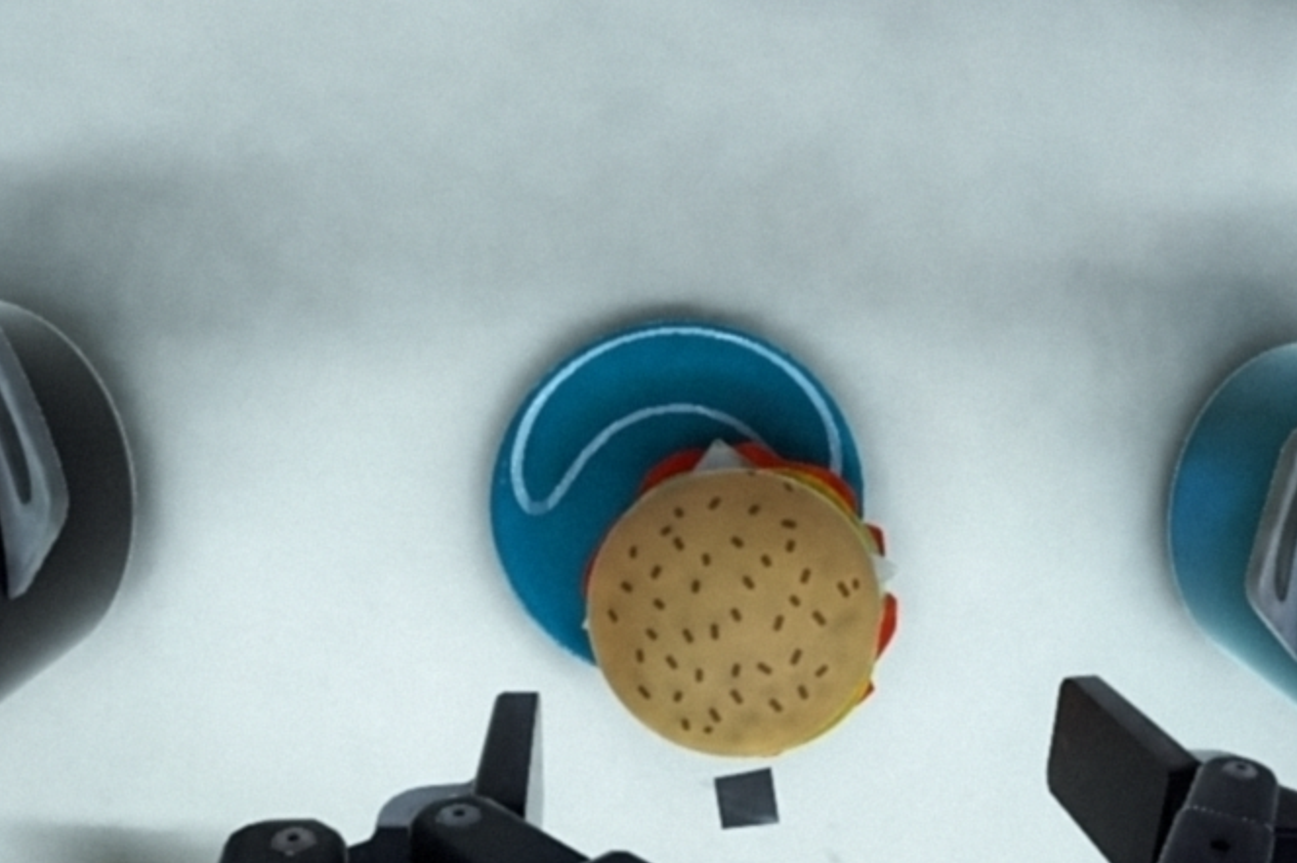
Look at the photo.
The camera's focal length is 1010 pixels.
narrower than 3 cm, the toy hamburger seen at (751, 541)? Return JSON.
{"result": false}
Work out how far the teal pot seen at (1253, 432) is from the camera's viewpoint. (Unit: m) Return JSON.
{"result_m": 0.239}
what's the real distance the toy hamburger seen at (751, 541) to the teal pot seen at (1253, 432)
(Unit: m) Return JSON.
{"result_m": 0.149}
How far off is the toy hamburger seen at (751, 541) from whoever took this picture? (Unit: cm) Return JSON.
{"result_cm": 21.0}
